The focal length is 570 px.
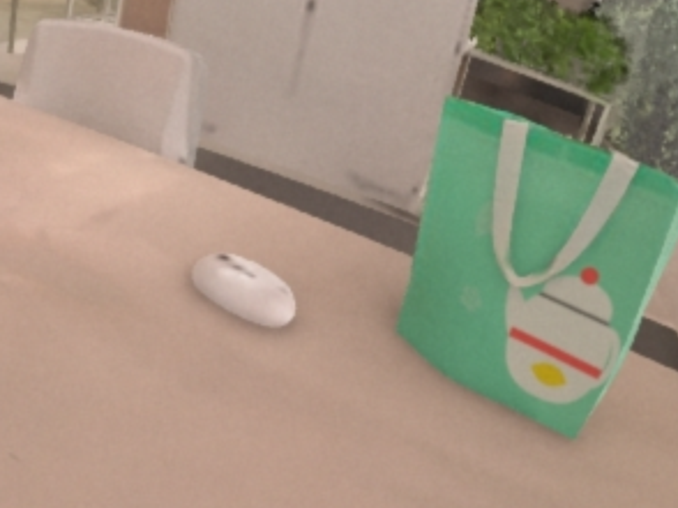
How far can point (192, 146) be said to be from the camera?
39.32 inches

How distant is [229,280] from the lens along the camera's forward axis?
0.553 meters

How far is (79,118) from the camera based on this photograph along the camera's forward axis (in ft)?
3.498

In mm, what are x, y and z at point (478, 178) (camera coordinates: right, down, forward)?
(134, -69, 531)

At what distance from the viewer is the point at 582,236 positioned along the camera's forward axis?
1.574ft

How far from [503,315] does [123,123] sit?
836 mm

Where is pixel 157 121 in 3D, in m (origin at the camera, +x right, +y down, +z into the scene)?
(-0.338, -0.252, 1.015)

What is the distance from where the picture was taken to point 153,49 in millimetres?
990

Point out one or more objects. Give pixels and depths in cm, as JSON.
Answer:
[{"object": "white computer mouse", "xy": [238, 280], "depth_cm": 55.3}, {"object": "green tote bag", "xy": [524, 310], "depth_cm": 52.6}]

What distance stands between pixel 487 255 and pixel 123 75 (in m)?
0.823

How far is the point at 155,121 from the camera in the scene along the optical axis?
1.017m

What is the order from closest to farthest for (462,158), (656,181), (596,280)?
1. (656,181)
2. (596,280)
3. (462,158)

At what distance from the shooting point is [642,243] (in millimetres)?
473

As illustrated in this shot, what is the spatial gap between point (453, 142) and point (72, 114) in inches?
33.69

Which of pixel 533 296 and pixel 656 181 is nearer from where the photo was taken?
pixel 656 181

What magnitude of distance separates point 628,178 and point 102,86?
3.183ft

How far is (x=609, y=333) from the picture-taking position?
498 mm
